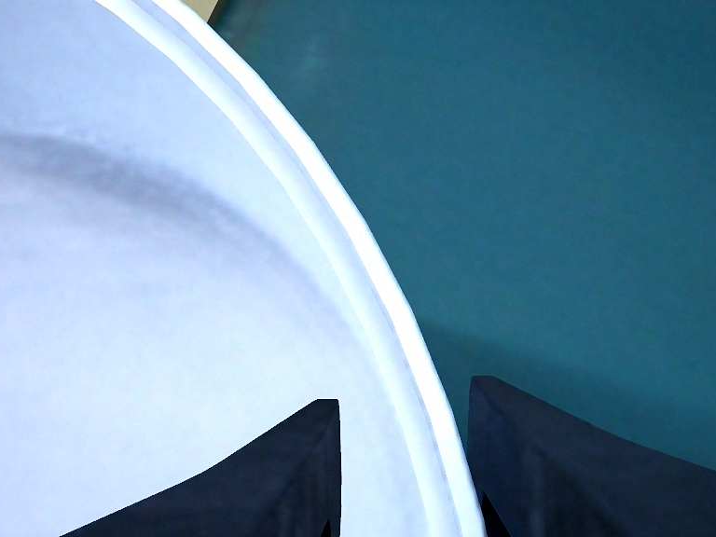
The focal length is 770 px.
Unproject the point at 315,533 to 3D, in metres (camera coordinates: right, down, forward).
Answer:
(-0.004, 0.023, 0.068)

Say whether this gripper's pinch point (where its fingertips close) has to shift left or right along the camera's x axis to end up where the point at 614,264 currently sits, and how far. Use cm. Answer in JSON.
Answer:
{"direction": "right", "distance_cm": 5.7}

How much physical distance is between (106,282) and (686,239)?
13.5 centimetres

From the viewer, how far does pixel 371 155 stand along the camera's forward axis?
0.197 metres

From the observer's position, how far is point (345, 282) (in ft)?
0.217

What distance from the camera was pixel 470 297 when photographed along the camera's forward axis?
7.28 inches

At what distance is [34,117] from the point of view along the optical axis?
13.4 cm

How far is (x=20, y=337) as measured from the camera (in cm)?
14.2

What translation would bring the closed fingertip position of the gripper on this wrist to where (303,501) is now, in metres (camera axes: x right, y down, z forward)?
(-0.010, -0.002, -0.031)

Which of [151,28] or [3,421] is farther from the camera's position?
[3,421]

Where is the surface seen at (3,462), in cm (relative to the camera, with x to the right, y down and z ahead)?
(-6.1, 3.4, 13.7)

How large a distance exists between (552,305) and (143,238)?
9.6 cm

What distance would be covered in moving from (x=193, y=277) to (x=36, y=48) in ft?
0.163

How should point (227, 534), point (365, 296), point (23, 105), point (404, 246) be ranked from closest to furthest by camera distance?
point (227, 534)
point (365, 296)
point (23, 105)
point (404, 246)

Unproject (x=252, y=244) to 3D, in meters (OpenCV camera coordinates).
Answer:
(-0.019, -0.004, 0.137)

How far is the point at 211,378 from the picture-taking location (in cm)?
13.8

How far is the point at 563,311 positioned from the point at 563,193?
31 millimetres

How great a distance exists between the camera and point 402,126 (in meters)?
0.199

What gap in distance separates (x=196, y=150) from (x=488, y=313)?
9.3 cm

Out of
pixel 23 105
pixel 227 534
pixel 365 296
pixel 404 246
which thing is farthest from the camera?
pixel 404 246

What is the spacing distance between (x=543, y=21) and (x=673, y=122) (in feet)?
0.145

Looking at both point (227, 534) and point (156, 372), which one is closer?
point (227, 534)

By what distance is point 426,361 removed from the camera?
0.197 ft

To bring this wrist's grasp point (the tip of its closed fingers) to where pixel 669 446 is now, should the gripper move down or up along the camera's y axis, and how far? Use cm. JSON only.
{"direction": "down", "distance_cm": 2.0}

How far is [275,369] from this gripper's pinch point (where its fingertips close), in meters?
0.050

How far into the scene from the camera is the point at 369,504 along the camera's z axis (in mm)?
129
